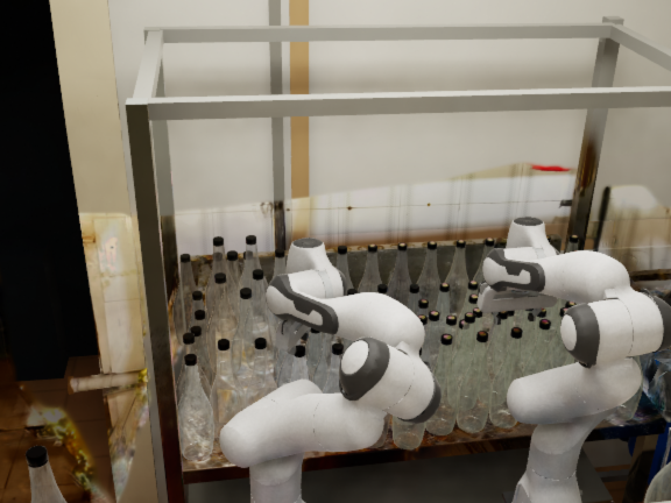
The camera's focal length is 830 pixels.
Relative to the camera, the bottle at pixel (472,384) sits at a depth of 2.2 m.
Judging by eye, pixel (416,495) is 2.6 m from the camera.
Pixel (580,176) is farther from the camera than pixel (515,273) by 0.9 m.
